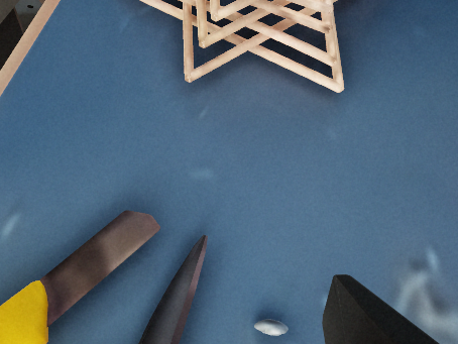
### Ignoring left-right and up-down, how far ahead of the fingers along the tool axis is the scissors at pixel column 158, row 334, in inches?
Still 3.0 in.

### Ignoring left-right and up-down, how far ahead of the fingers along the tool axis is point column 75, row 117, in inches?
Still 6.6 in.

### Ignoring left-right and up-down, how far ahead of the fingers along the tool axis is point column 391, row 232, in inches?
Still 4.6 in.

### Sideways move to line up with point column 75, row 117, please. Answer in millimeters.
Looks like 31 mm left.

